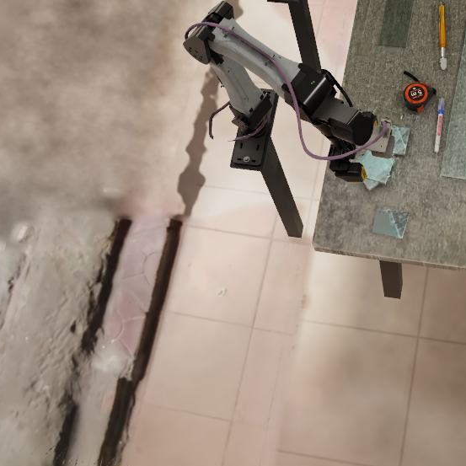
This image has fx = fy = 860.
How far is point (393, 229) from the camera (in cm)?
193.1
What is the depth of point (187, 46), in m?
1.70
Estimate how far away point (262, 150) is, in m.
2.02
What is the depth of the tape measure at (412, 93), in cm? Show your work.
Physical size ≈ 6.6 cm
Edge pixels: (405, 106), (420, 82)
Apparent size = √((420 − 405)² + (106 − 82)²) = 28 px
Depth = focal length × physical size / apparent size = 860 × 6.6 / 28 = 202.7 cm
